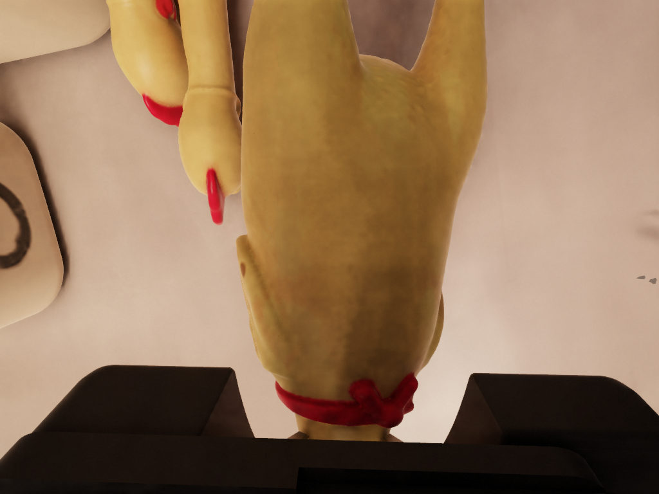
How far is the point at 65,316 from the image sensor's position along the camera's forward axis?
30.2cm

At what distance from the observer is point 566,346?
223 millimetres

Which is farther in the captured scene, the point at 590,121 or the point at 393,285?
the point at 590,121

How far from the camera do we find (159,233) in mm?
270

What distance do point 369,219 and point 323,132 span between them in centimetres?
2.7

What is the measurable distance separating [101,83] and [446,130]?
0.26 m

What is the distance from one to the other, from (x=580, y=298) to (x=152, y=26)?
28.9 centimetres

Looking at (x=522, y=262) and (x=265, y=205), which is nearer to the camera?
(x=265, y=205)

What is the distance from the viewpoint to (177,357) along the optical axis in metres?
0.28

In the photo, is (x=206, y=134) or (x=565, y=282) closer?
(x=206, y=134)

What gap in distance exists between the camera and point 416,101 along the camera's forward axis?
0.11 meters

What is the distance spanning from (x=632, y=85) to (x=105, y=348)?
0.40 meters

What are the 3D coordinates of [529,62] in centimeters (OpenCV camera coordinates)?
(11.1, -10.2, 20.2)

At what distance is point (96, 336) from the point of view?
0.979 ft

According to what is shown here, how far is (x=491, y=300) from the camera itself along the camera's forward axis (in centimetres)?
22.8

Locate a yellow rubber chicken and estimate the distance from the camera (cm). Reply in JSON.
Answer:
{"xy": [372, 209], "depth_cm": 10.3}

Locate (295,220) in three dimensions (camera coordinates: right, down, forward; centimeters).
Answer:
(-1.0, -0.7, 10.4)

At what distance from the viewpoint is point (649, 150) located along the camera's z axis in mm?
197
